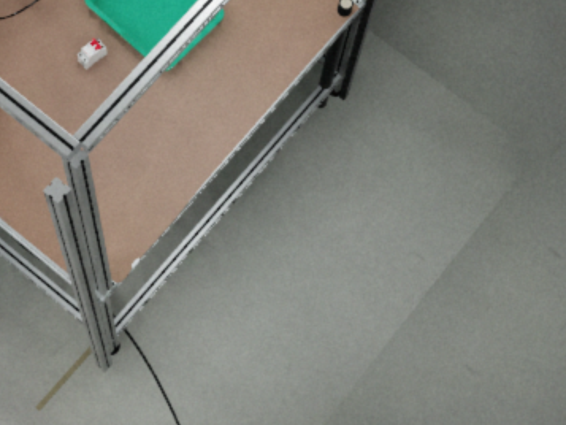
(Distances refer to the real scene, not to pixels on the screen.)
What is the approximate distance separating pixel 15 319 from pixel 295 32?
1.33 m

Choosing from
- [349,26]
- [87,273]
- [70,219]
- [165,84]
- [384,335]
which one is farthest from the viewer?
[384,335]

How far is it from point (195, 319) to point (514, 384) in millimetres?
1058

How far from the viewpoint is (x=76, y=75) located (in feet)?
13.90

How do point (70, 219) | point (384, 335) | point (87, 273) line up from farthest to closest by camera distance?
point (384, 335) → point (87, 273) → point (70, 219)

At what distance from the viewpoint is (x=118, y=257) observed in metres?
4.09

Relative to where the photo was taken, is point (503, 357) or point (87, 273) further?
point (503, 357)

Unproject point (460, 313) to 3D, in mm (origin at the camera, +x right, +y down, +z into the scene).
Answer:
(584, 331, 4901)

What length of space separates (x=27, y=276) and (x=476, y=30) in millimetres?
1768

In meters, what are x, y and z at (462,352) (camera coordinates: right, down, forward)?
(0.585, 0.458, 4.864)

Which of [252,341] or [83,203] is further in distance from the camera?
[252,341]

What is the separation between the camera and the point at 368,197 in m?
4.99

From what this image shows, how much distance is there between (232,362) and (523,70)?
143.6cm

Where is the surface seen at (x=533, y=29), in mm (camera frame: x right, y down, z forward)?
(871, -636, 5205)

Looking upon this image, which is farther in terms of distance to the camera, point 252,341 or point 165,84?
point 252,341

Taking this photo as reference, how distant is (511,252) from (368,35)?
35.29 inches

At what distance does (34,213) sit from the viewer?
4114mm

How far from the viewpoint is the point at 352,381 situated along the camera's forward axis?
15.785ft

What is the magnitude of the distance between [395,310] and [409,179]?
0.45m

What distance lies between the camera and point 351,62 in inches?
187.94

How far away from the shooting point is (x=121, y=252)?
409.9 centimetres

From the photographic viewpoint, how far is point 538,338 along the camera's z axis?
16.057 ft

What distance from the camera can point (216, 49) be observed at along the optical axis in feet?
14.06
